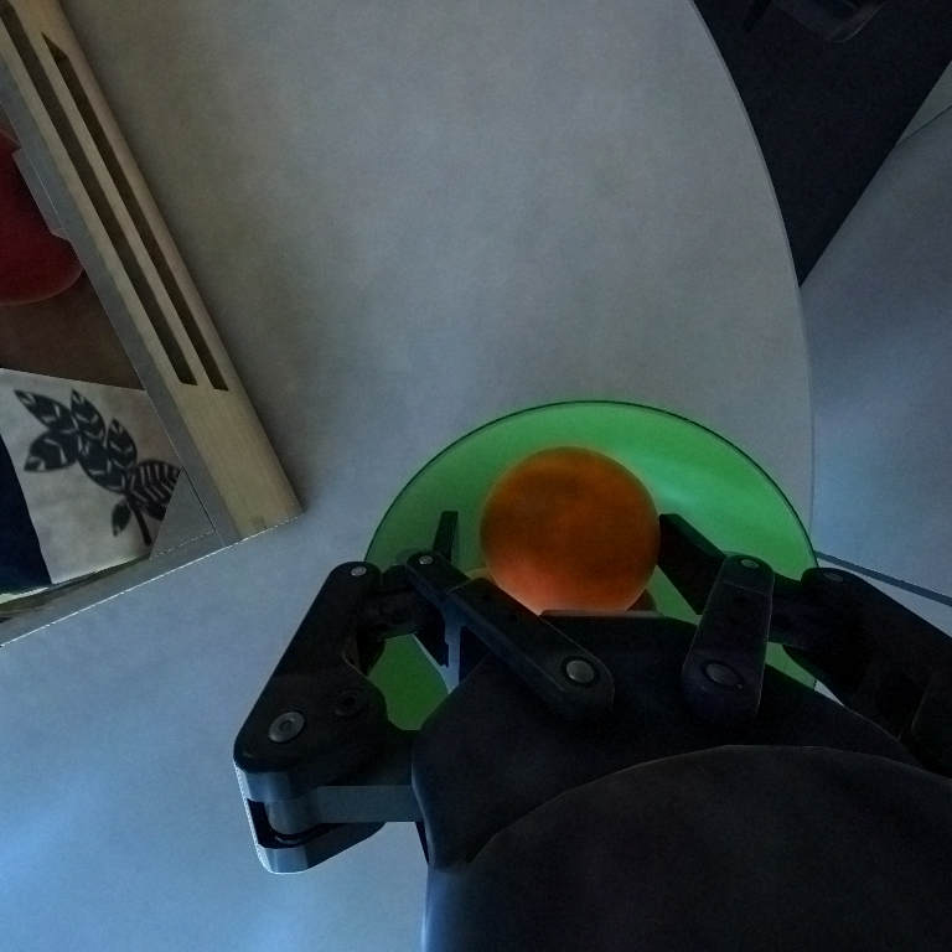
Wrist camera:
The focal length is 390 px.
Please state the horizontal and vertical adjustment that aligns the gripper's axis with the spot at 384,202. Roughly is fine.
8 cm to the left, 14 cm up.
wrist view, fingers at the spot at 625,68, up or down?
Up.
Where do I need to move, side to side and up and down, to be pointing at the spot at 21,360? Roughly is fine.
27 cm to the left, 7 cm up.
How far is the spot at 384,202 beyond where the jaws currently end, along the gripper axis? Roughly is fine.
Approximately 7 cm.
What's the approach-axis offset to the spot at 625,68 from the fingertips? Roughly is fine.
Approximately 8 cm.
